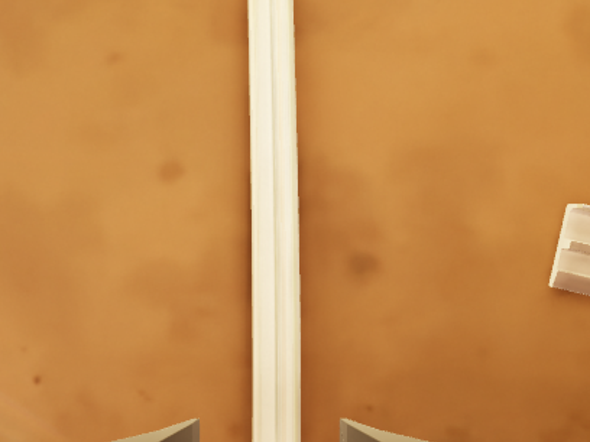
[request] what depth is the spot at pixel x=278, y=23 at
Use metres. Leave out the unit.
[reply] 0.203
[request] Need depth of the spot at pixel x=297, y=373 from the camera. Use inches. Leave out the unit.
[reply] 8.2
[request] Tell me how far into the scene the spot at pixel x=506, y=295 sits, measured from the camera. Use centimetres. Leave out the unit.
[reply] 22.4
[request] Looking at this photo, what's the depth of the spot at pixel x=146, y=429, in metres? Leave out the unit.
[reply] 0.213
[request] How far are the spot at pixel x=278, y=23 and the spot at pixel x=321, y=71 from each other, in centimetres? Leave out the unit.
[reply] 3.2
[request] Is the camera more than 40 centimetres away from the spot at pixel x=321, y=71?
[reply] no
